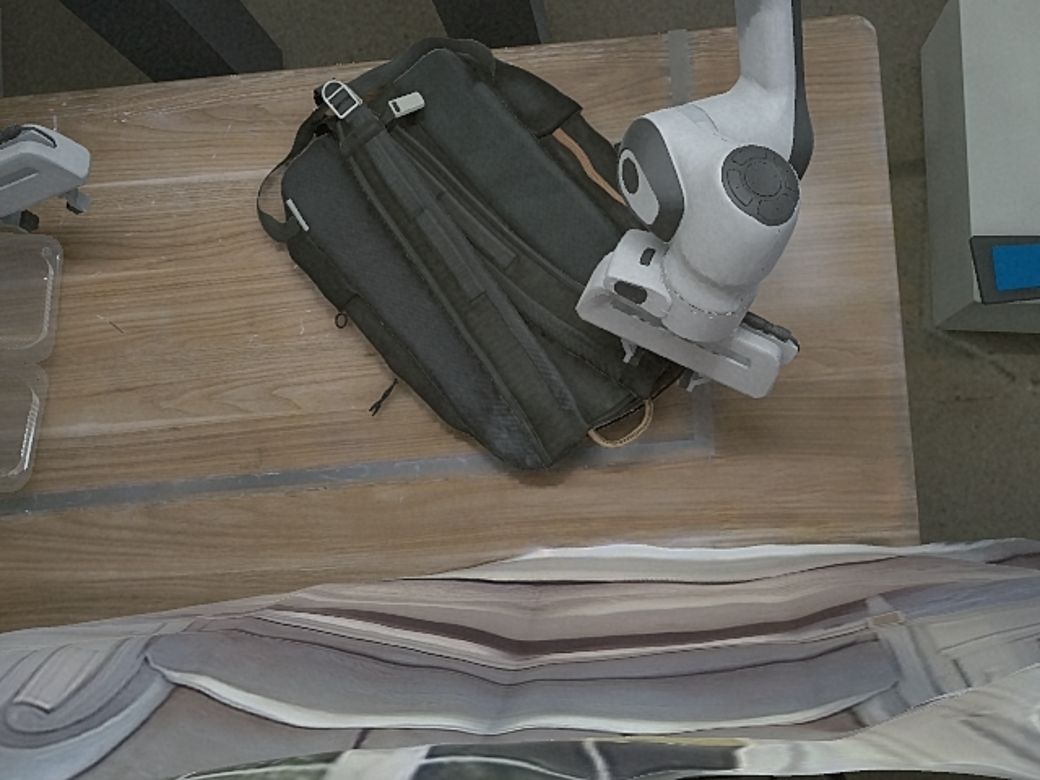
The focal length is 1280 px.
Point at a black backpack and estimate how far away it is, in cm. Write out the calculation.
Pixel: (509, 242)
Endpoints: (315, 87), (659, 394)
Size in the image = sqrt((659 - 315)**2 + (394 - 87)**2) = 461 px
Actual size ~ 48.5 cm
Distance from the camera = focal length * actual size / size in the image = 1280 * 48.5 / 461 = 134.7 cm
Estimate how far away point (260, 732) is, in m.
0.935
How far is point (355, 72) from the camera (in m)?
1.458
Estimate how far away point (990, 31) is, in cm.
195.4
